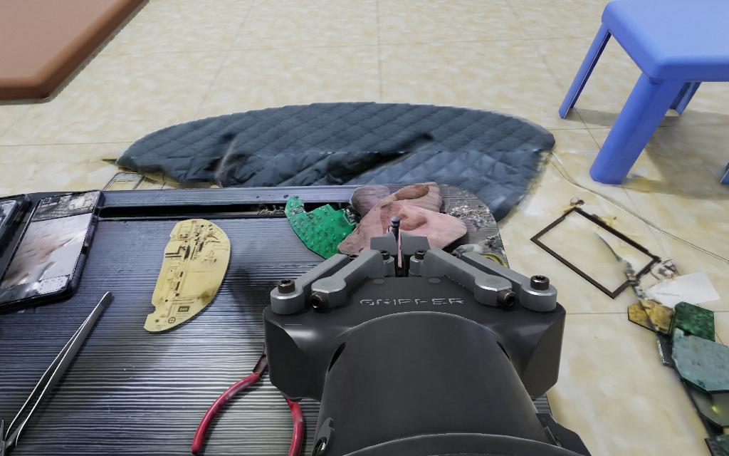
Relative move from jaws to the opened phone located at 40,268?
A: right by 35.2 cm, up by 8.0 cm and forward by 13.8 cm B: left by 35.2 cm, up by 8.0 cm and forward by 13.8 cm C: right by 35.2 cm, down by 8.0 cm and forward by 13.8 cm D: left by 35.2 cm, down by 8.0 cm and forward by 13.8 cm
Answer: D
